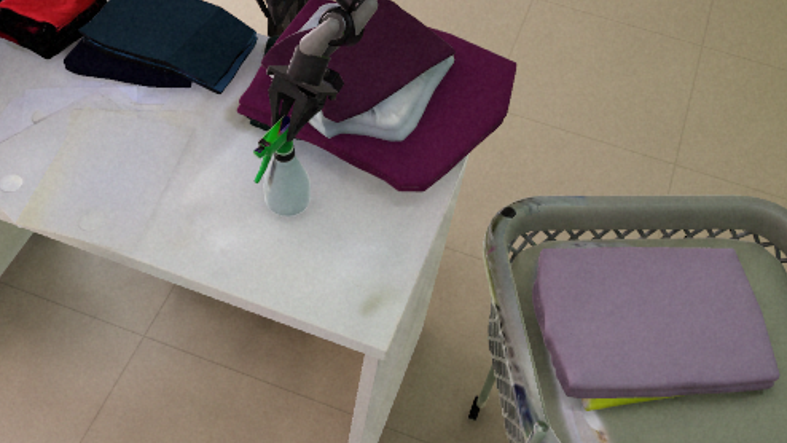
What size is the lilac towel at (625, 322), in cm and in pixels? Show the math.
Real size ≈ 40.1 cm
Edges: (538, 322), (764, 322)
Size in the image = 764 - 538 = 226 px
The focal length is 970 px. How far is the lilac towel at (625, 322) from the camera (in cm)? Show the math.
Depth = focal length × real size / size in the image = 970 × 40.1 / 226 = 172.1 cm
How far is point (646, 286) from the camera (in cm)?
170.5
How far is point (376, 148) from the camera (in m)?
1.693
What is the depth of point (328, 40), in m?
1.459
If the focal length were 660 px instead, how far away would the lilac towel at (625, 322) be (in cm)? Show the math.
Depth = focal length × real size / size in the image = 660 × 40.1 / 226 = 117.1 cm
